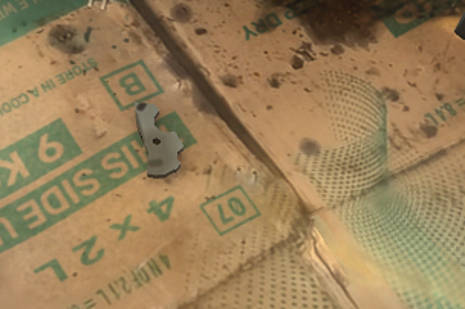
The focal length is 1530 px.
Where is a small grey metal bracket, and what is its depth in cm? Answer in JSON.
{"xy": [164, 167], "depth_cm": 111.8}
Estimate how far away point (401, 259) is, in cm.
109.7
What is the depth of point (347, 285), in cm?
108.3
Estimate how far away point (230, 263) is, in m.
1.08
